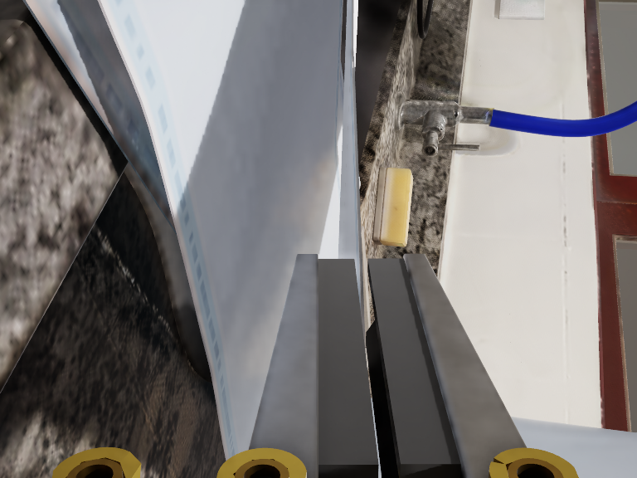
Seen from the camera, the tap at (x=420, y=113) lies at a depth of 35 inches.
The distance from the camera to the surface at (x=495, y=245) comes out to 34 inches.
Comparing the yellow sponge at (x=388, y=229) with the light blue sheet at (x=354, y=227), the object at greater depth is the yellow sponge.
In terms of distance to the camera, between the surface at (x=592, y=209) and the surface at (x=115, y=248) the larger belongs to the surface at (x=592, y=209).
